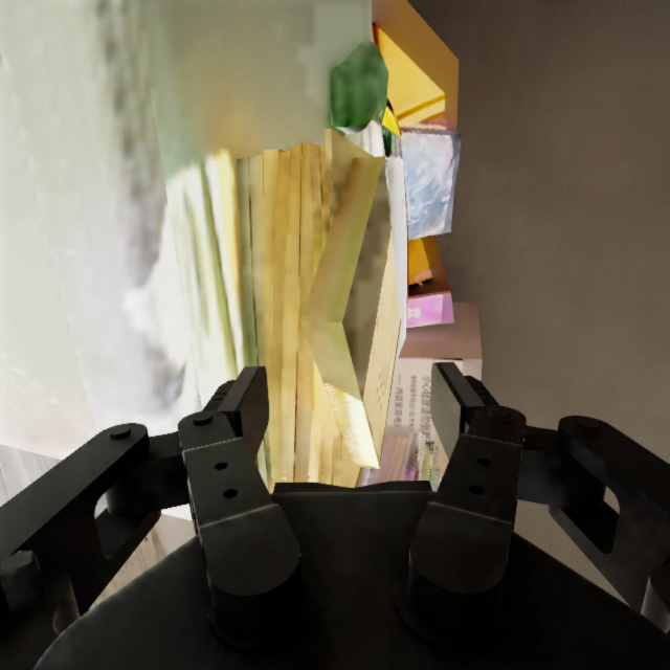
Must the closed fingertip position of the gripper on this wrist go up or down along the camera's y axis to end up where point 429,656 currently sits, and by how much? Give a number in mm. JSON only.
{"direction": "down", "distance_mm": 19}

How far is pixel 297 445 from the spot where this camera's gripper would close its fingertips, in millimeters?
123

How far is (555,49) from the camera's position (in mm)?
1202

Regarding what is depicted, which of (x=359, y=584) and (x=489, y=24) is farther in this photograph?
(x=489, y=24)

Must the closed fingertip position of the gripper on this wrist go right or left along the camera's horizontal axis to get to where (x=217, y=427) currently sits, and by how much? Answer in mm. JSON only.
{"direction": "left", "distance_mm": 34}

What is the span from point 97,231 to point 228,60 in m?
0.119

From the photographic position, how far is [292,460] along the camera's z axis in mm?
265

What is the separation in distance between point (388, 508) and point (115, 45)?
181 millimetres

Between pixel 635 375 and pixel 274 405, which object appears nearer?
pixel 274 405

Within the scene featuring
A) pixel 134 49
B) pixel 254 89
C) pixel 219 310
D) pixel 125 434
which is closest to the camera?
pixel 125 434

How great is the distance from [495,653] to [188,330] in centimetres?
18.1

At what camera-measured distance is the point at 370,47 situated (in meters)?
0.464

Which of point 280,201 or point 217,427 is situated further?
point 280,201

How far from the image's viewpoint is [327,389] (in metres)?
0.234

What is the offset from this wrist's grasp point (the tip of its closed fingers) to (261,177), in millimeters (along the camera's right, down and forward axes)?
(-46, -107, 87)

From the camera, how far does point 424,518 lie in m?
0.064

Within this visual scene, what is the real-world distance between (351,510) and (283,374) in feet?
0.577

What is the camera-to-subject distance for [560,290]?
55.25 inches

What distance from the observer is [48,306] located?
275 mm

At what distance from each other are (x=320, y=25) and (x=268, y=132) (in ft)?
0.513

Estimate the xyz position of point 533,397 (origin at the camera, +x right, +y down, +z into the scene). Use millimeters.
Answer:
(701, 220, 1544)

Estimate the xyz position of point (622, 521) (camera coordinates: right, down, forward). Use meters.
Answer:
(0.056, 0.036, 0.085)

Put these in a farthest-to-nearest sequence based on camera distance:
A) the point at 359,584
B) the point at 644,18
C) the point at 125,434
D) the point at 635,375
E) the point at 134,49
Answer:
the point at 635,375, the point at 644,18, the point at 134,49, the point at 125,434, the point at 359,584

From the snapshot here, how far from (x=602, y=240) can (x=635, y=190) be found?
157mm

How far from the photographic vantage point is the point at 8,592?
0.067 meters

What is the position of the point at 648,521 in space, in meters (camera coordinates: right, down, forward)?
(0.056, 0.033, 0.078)

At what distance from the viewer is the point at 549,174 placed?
130.5 cm
